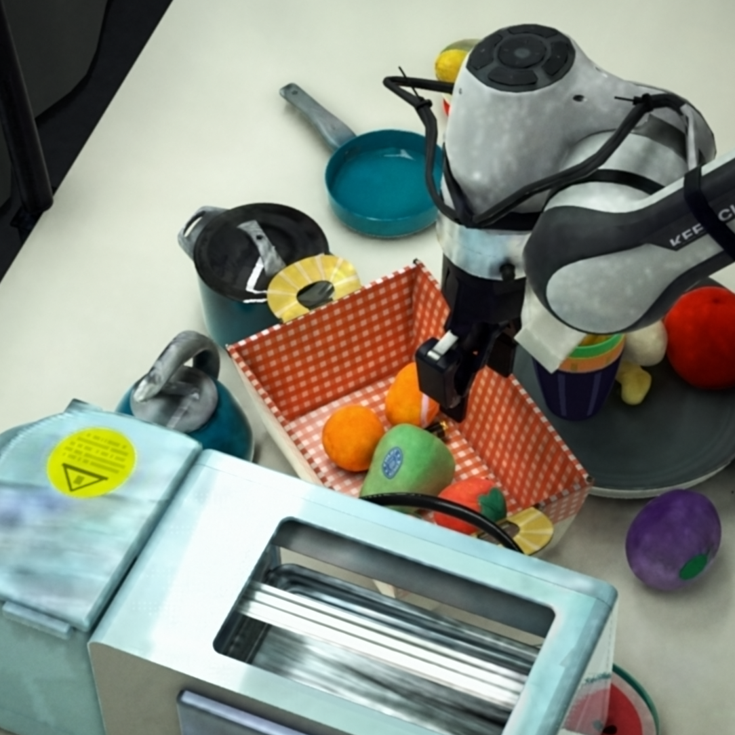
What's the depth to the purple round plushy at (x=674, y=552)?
Looks like 1.88 m.
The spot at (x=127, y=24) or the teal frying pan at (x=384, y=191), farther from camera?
the spot at (x=127, y=24)
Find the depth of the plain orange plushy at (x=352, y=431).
Its depth is about 1.97 m.
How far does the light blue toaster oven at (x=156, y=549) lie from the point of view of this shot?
Looks like 1.72 m.
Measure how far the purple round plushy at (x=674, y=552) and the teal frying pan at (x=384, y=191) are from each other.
0.49 m or so.
